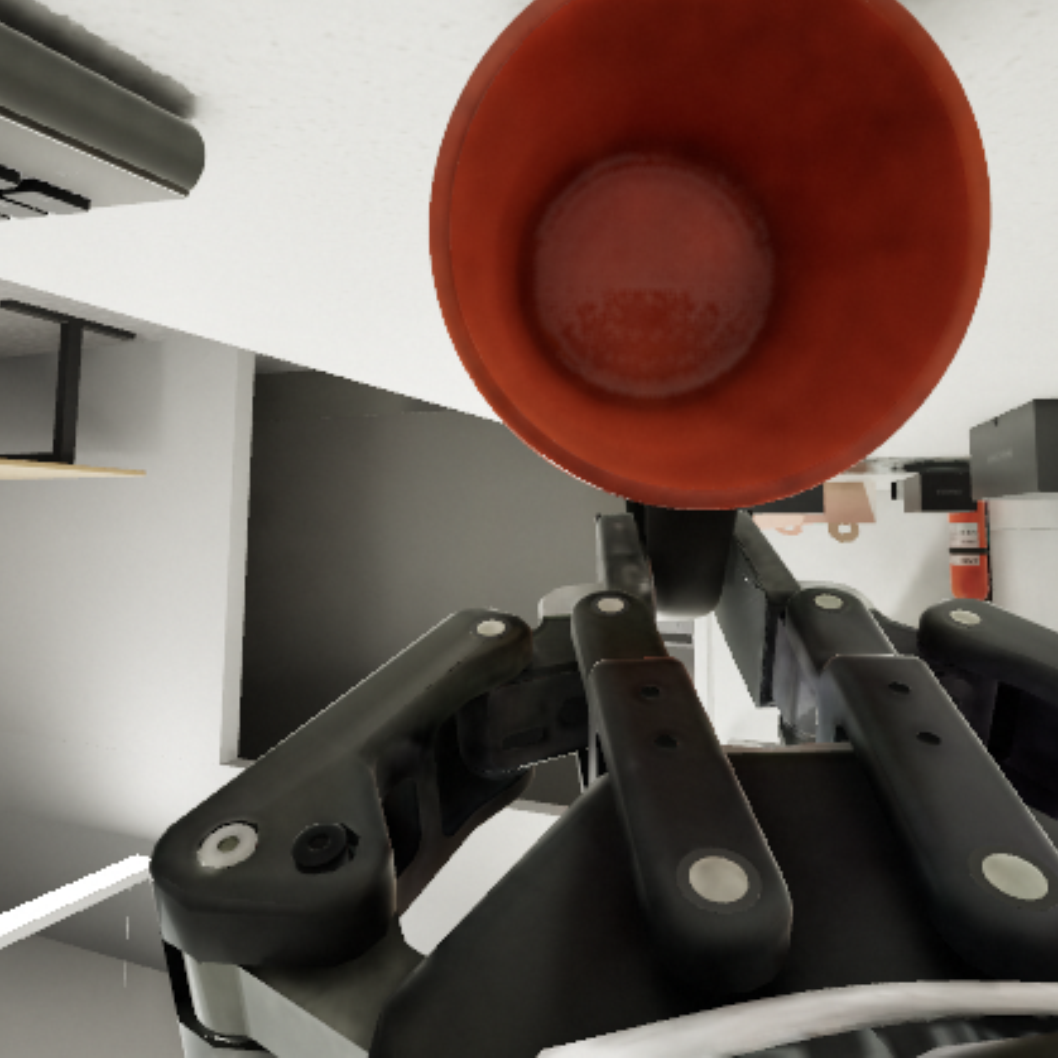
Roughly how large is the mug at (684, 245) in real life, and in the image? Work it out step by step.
Actual size ≈ 8.7 cm
Edges: (502, 422), (916, 20)
Size in pixels = √((916 − 502)² + (422 − 20)²) = 577 px
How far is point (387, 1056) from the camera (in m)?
0.062
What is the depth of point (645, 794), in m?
0.077
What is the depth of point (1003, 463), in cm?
72.4
